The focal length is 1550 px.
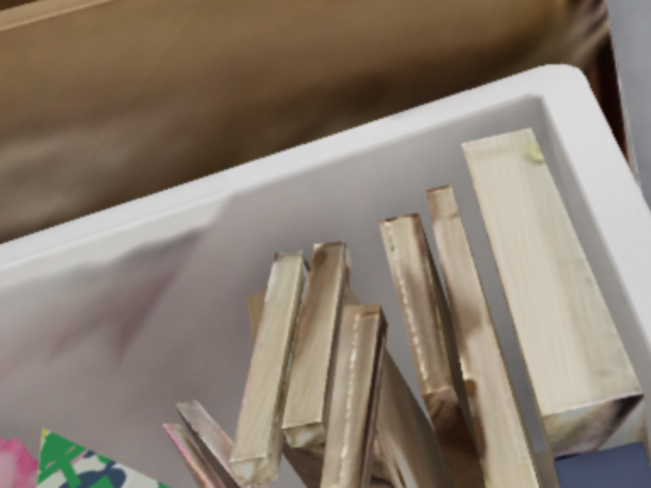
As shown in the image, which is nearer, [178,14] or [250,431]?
[250,431]

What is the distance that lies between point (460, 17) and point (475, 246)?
0.088 meters

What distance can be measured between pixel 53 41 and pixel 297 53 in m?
0.093

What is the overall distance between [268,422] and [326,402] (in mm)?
21

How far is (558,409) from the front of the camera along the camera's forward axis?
1.469 feet

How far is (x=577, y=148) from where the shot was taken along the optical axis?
53.1cm

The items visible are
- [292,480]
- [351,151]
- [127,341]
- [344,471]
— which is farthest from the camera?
[292,480]

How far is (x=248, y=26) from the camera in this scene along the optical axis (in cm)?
58.4

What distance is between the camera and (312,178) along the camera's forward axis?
0.573 metres

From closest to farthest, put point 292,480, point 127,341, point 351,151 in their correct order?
point 351,151 < point 127,341 < point 292,480

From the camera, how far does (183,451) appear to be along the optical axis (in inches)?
23.07

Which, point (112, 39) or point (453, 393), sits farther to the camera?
point (112, 39)

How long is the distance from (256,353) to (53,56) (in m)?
0.146

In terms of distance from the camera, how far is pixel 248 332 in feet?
2.007

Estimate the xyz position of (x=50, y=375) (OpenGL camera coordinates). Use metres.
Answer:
(-0.109, -0.052, -0.612)

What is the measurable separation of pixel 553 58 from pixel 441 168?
0.214 ft

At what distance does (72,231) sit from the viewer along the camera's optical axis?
585 millimetres

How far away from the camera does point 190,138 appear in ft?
2.023

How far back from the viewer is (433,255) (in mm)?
600

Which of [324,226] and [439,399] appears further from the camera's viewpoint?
[324,226]

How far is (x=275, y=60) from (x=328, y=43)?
0.021 meters

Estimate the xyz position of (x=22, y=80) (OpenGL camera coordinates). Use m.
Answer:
(-0.117, 0.063, -0.599)

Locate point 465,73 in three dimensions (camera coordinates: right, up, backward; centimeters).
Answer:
(5.4, 6.6, -59.9)
